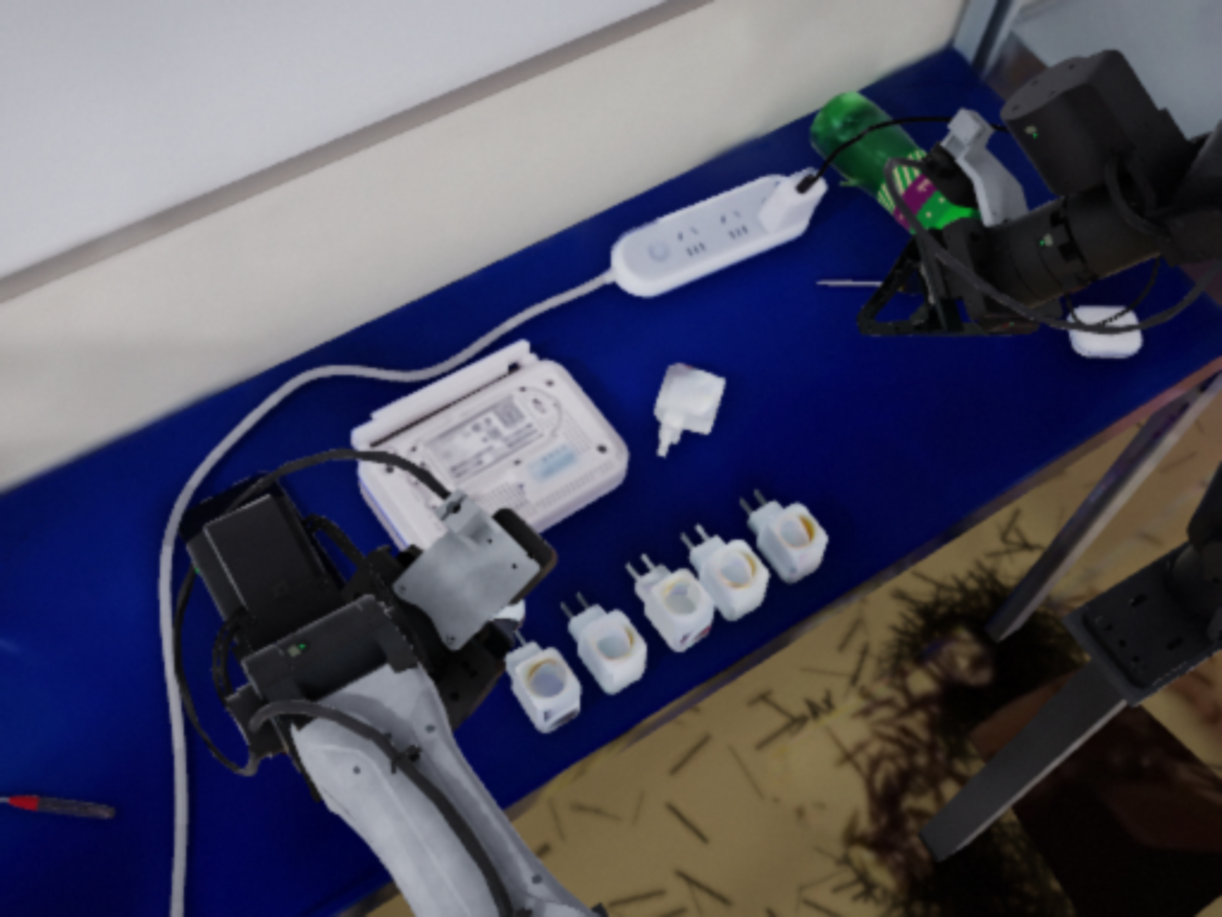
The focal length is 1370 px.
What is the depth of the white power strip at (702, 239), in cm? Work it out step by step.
Physical span ≈ 6.0 cm
Edge pixels: (689, 207), (715, 272)
Apparent span = √((715 - 689)² + (272 - 207)²) = 70 px
Depth = focal length × physical span / apparent span = 1370 × 6.0 / 70 = 117.4 cm
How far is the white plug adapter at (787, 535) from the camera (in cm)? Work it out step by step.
Physical span ≈ 7.7 cm
Edge pixels: (754, 490), (814, 570)
Apparent span = √((814 - 754)² + (570 - 490)²) = 100 px
Depth = focal length × physical span / apparent span = 1370 × 7.7 / 100 = 105.5 cm
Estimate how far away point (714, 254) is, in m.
1.152
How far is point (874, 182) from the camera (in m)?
1.196
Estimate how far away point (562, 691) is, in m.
0.929
